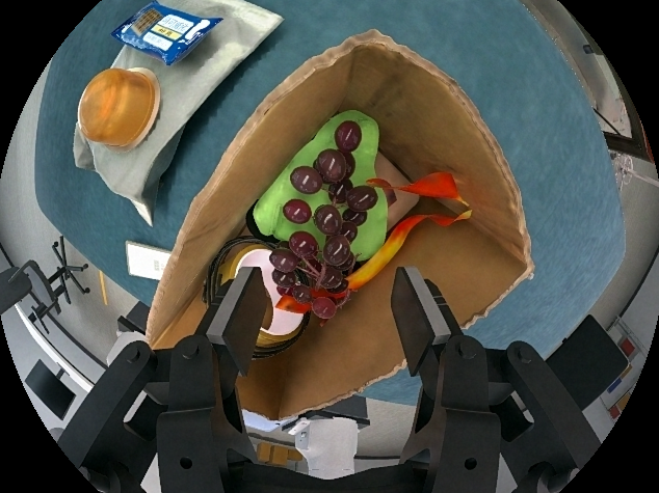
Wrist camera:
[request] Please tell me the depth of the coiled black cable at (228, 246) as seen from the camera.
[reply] 0.191 metres
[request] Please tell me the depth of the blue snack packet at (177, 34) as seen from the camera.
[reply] 0.098 metres
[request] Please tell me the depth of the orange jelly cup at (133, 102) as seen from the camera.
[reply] 0.113 metres
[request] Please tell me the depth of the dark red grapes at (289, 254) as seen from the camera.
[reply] 0.174 metres
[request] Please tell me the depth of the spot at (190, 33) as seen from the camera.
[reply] 0.101 metres
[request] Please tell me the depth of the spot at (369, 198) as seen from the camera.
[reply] 0.154 metres
